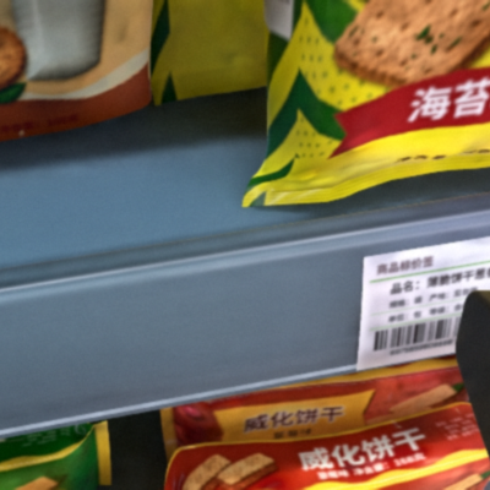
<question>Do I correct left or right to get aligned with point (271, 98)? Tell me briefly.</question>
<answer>Point (271, 98) is positioned to the gripper's right.</answer>
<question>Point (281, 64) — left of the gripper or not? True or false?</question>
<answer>false</answer>
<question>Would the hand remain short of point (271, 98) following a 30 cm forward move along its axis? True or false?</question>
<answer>false</answer>
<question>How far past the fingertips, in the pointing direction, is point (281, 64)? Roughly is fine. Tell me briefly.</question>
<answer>Point (281, 64) lies ahead of the gripper tips, along the gripper axis, by 0.12 m.</answer>
